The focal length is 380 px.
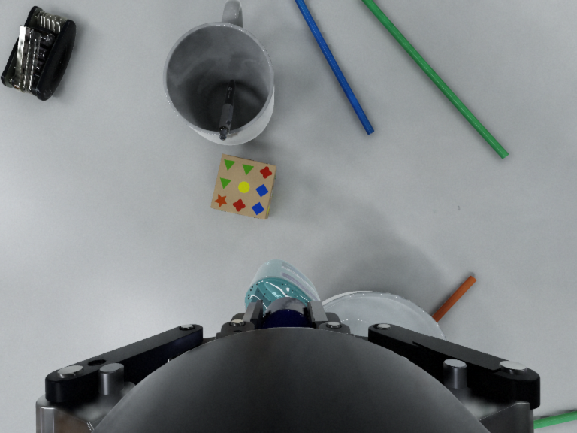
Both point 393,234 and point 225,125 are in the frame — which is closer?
point 225,125

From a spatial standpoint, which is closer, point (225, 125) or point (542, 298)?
point (225, 125)

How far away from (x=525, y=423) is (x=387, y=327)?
0.171ft

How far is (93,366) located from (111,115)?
14.51 inches

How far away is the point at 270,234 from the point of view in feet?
1.37

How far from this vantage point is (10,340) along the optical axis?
1.359ft

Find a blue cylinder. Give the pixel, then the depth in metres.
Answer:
[303, 10], 0.406 metres

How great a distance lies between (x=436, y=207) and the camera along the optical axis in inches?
16.56

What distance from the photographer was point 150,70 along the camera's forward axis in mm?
412

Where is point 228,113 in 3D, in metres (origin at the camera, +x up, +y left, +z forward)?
(0.085, 0.050, 0.317)

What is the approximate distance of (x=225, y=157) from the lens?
36.2 cm

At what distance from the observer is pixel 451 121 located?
41.9cm

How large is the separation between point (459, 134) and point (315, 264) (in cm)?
21.3

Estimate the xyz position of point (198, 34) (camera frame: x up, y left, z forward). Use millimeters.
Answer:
(154, 76, 322)

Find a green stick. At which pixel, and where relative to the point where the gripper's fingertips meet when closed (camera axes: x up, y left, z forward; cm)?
[466, 116], offset (16.1, -19.4, 22.1)

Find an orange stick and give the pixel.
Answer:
(448, 304)

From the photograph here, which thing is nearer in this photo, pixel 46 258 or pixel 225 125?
pixel 225 125

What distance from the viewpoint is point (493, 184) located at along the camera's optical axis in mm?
421

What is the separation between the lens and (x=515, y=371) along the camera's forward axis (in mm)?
98

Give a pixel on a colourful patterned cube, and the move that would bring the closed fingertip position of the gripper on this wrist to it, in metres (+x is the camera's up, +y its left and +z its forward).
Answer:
(235, 180), offset (0.087, 0.049, 0.170)

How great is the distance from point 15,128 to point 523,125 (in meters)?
0.55
